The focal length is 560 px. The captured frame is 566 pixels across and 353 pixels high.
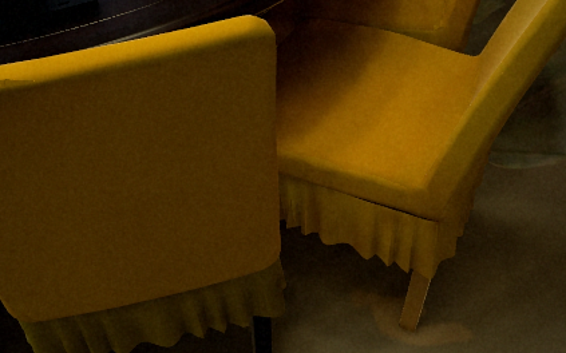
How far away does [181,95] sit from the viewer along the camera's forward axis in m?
0.51

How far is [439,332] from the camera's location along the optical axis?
1249 mm

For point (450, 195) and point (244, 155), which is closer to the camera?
point (244, 155)

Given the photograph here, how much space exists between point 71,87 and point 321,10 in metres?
0.98

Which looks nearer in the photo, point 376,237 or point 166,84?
point 166,84

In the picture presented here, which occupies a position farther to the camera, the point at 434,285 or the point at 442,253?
the point at 434,285

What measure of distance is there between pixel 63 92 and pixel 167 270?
406 mm

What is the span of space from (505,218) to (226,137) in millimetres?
1102

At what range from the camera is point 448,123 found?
3.317ft

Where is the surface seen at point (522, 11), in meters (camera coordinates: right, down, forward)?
(0.402, -0.278, 0.982)

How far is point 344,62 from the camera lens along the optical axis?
1152 mm

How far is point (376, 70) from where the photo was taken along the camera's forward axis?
44.31 inches

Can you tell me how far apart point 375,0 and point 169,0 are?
70.5cm

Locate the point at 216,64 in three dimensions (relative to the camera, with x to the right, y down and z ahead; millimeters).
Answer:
(-59, -98, 494)

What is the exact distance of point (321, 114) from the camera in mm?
1046

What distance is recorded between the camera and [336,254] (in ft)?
4.63

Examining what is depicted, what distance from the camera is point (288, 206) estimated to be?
43.19 inches
